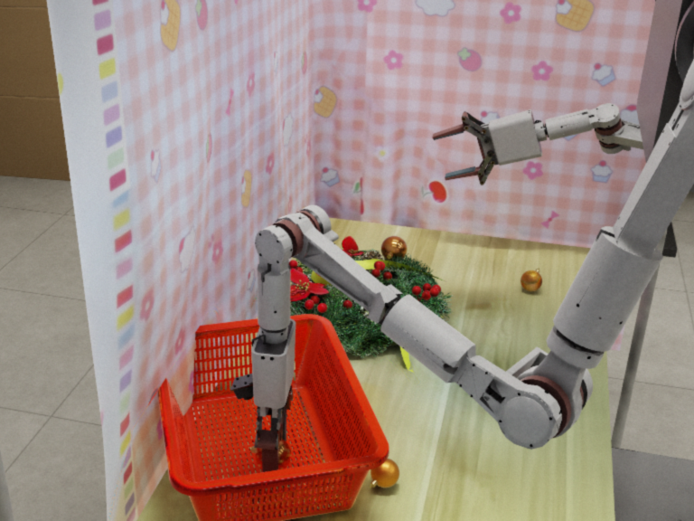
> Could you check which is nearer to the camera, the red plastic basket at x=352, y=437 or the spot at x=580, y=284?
The spot at x=580, y=284.
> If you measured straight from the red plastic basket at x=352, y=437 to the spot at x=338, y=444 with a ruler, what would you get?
Straight line: 0.05 metres.
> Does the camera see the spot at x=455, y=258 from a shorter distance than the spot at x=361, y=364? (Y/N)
N
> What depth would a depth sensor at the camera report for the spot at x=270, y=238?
It's about 1.05 metres away.
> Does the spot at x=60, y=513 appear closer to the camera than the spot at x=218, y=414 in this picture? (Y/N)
N
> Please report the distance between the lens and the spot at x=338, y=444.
1.26 metres or so.
